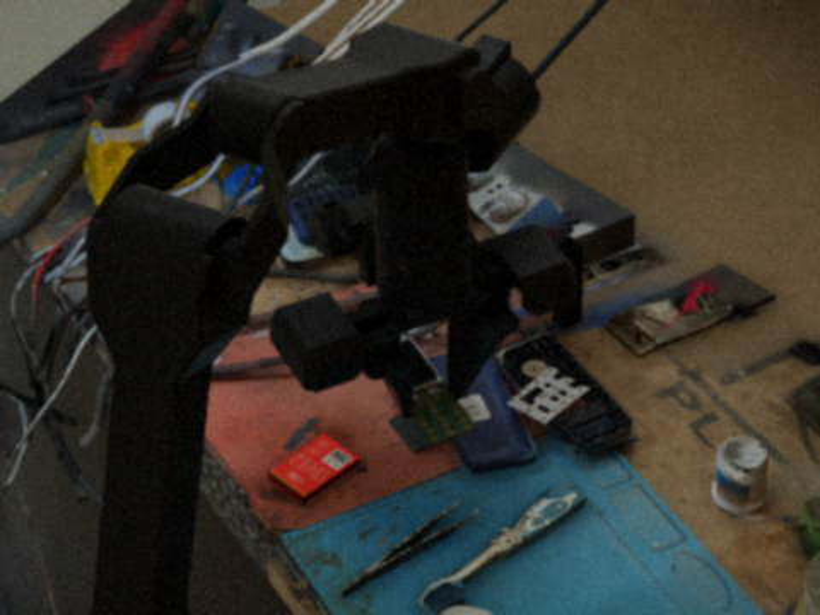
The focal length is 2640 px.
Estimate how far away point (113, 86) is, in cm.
202.9
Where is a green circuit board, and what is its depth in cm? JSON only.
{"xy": [446, 415], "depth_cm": 167.2}
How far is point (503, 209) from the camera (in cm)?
190.1
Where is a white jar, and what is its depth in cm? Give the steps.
Pixel: (742, 479)
Opposite edges: (740, 436), (740, 517)
Size in the image = 517 - 436 = 81 px
Real size: about 5.3 cm
Depth = focal length * real size / size in the image = 2640 * 5.3 / 81 = 172.7 cm
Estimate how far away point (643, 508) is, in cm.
170.3
